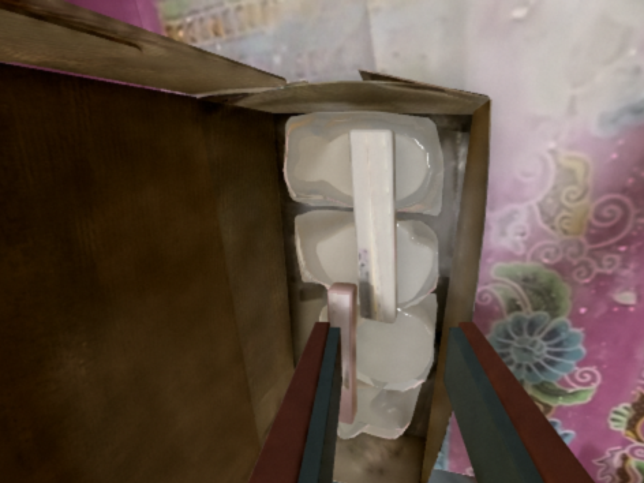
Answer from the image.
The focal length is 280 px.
Sanity check: how long is the white bar near (x=378, y=240) really? I need it in mm. Answer: 95 mm.
What's the grasp width for the white bar near (x=378, y=240)? I need it in mm. Answer: 20 mm.
Please tell me the depth of the white bar near (x=378, y=240) as seen from the camera. I need it in mm. Answer: 135 mm.
